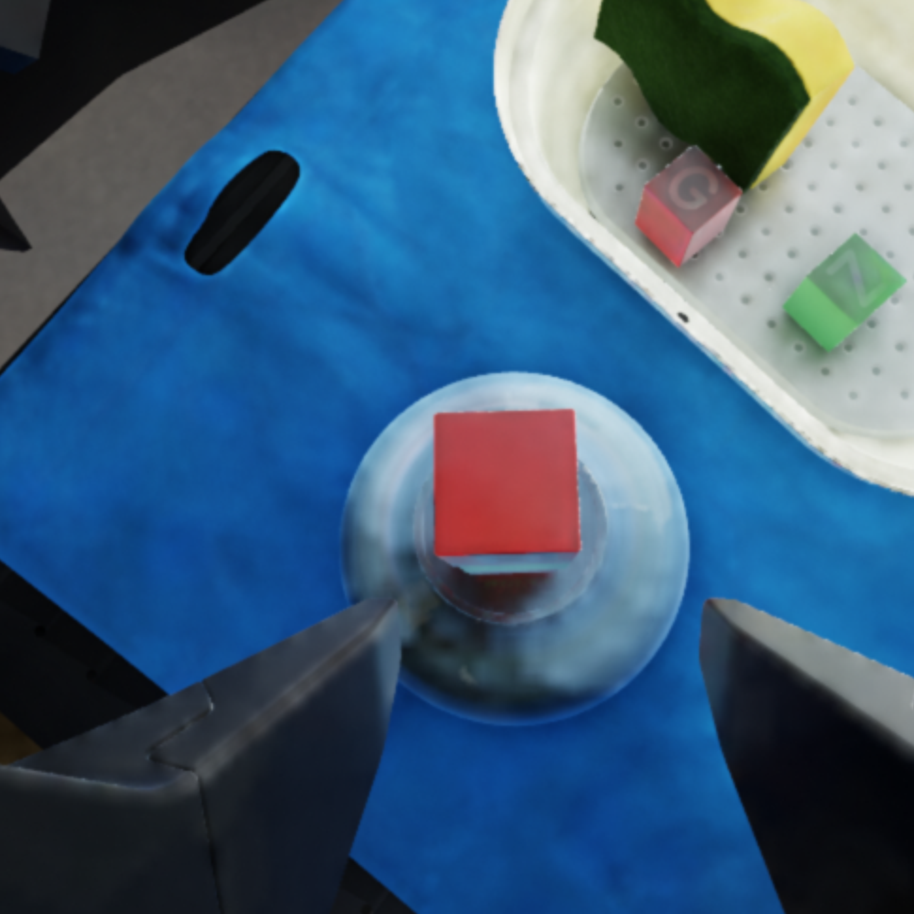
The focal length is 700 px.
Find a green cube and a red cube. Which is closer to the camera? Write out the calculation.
Green cube: pixel (848, 302), depth ≈ 28.3 cm
Red cube: pixel (517, 498), depth ≈ 14.1 cm
Depths: 14.1 < 28.3
Answer: red cube
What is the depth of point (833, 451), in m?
0.26
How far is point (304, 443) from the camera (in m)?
0.31
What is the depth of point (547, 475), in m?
0.14
